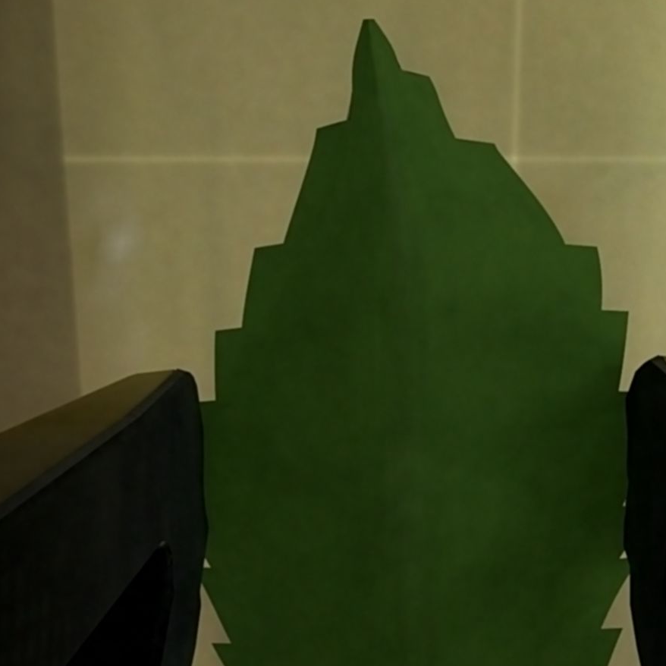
**Question:** Let me know the depth of the green leaf seen at x=421, y=569.
**Answer:** 70 mm

**Question:** Pixel x=251, y=631 vs pixel x=11, y=502, which is nearer the lens?
**Answer:** Pixel x=11, y=502

**Question:** How much distance lies between the green leaf seen at x=421, y=569 and pixel x=319, y=432, point to point?
**Answer:** 13 mm

**Question:** What's the spatial distance between pixel x=320, y=168 and pixel x=287, y=488?
**Answer:** 25 mm

**Question:** Give the depth of pixel x=319, y=432 relative to the camera.
**Answer:** 71 mm

**Question:** Guess how far pixel x=320, y=168 is from the lens.
**Answer:** 66 mm

